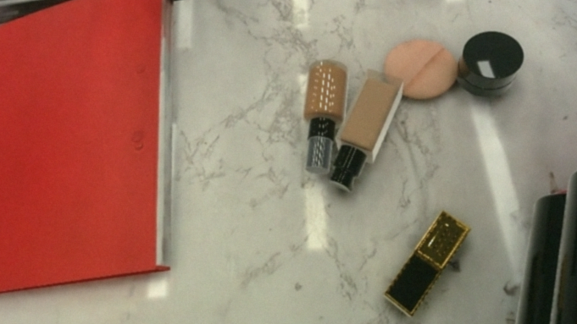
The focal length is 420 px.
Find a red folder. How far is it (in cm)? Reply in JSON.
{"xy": [36, 139], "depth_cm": 42.3}
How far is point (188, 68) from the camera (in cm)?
43.8
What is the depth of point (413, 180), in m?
0.343
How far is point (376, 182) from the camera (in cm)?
34.9
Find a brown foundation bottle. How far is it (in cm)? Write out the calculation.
Location: (332, 108)
Opposite edges: (304, 98), (346, 103)
Apparent size = √((346 - 304)² + (103 - 98)²) = 42 px
Real size ≈ 3.6 cm
Depth = focal length · real size / apparent size = 420 · 3.6 / 42 = 36.0 cm
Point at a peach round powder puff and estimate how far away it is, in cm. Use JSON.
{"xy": [414, 61], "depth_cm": 37.5}
